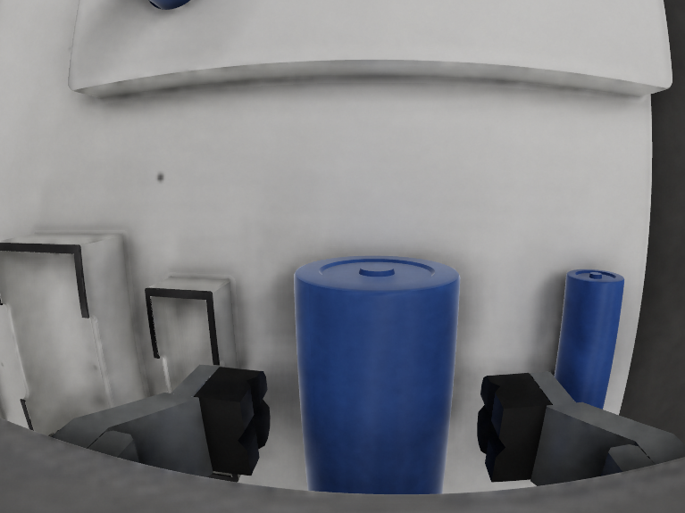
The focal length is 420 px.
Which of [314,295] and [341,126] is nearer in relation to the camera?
[314,295]

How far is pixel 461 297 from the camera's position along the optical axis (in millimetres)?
100

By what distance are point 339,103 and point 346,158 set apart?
13 mm

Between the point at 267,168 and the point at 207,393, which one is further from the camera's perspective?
the point at 267,168

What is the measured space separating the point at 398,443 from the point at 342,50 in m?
0.08

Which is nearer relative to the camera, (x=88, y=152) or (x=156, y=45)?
(x=156, y=45)

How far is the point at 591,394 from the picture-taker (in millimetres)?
86

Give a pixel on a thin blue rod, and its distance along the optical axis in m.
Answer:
(588,334), 0.084 m

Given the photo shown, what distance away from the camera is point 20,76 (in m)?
0.10

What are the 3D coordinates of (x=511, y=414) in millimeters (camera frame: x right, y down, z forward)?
(30, 29, 68)

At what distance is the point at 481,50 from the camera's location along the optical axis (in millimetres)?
76

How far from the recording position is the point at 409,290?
6.8 centimetres

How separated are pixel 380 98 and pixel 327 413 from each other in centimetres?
7.0

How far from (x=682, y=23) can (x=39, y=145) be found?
20.2 cm

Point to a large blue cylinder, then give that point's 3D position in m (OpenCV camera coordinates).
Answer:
[391, 443], at (0.009, 0.035, 0.073)

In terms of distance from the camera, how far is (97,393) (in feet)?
0.38

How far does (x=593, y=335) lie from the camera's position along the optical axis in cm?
8.3

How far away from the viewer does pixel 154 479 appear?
3.8cm

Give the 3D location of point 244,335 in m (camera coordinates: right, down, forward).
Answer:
(-0.026, 0.021, 0.107)
